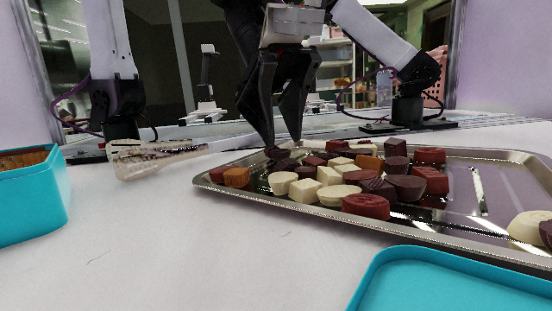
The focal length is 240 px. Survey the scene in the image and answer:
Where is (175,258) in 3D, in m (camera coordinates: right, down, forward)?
(-0.069, 0.071, 0.167)

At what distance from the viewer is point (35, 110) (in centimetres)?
67.2

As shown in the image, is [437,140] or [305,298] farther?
[437,140]

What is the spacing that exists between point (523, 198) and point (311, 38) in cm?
117.7

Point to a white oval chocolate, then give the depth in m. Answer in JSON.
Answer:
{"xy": [337, 193], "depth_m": 0.218}

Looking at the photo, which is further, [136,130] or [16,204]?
[136,130]

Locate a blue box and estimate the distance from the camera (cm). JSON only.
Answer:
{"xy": [34, 216], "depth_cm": 20.6}

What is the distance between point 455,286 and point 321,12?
0.818 ft

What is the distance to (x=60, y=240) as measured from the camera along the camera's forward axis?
202 millimetres

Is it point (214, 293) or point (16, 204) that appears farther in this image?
point (16, 204)

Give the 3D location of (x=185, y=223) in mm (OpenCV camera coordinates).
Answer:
(-79, 59, 214)

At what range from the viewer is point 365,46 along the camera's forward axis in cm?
53.0

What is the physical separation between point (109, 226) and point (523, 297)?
0.286 m

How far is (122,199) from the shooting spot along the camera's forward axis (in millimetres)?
280

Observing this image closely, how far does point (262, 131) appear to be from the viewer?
350 millimetres

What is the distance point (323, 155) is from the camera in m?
0.323

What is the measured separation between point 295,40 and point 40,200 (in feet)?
0.998

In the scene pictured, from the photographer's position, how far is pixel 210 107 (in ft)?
3.910

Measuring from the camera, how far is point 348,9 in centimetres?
50.9
